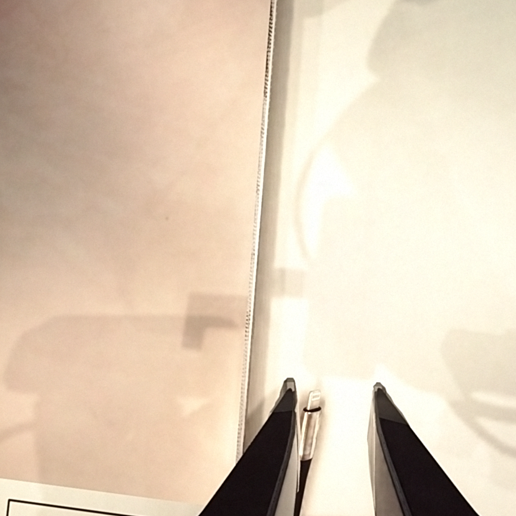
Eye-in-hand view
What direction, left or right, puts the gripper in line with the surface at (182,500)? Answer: From what I can see, left.
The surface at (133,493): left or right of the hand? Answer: Left, I think.
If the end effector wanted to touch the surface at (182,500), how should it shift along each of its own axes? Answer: It's 54 millimeters left, 61 millimeters down and 14 millimeters forward.
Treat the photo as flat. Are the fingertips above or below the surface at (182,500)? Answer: The fingertips appear above the surface at (182,500) in the photo.
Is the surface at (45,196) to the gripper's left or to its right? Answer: For the surface at (45,196), it's left.
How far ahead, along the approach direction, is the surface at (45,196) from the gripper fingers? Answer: Around 78 millimeters forward.
